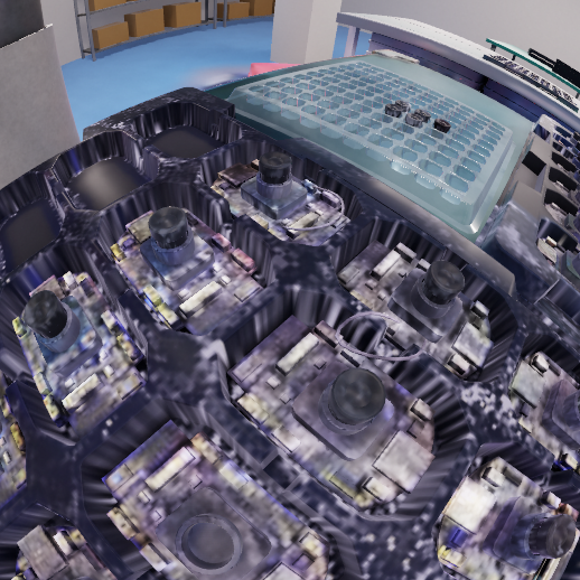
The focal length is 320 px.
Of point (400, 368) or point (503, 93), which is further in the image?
point (503, 93)

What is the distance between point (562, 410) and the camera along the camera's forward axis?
0.09 m

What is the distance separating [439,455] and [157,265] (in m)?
0.12

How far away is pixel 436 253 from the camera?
126 millimetres

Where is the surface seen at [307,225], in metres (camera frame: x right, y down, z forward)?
(0.007, -0.027, 0.132)

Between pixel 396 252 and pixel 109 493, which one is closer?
pixel 109 493

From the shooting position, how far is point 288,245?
0.12 m

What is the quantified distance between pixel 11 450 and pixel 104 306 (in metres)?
0.07

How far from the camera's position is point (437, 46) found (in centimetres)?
82.9

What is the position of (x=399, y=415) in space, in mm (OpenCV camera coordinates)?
(34, 40, 92)

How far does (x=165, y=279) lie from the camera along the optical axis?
0.11 meters

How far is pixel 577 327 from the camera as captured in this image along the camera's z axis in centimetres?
12.3

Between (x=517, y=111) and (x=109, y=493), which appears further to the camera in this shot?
(x=517, y=111)

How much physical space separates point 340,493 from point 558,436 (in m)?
0.09

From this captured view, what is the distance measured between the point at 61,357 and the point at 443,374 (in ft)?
0.41

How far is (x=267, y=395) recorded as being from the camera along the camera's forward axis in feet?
0.31

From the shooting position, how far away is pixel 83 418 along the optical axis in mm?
83
